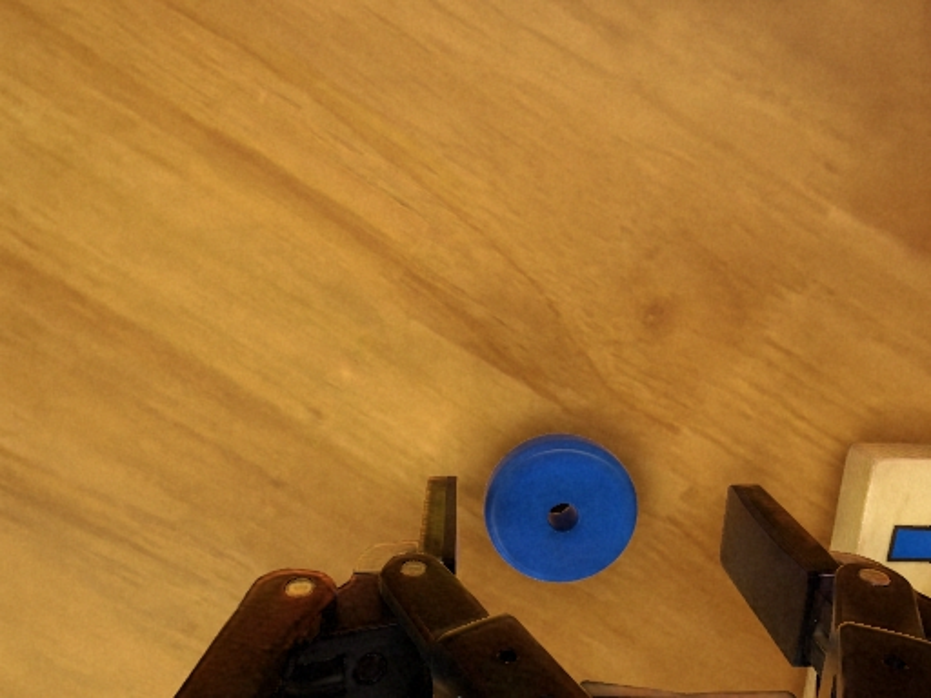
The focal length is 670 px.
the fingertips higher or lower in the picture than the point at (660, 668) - higher
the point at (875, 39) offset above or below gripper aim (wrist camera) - 0.110 m up
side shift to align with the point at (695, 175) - 0.024 m to the right
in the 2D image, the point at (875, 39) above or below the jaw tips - above
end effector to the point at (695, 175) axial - 0.009 m
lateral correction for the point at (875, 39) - right
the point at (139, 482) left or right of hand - left
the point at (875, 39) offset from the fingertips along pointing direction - 0.010 m
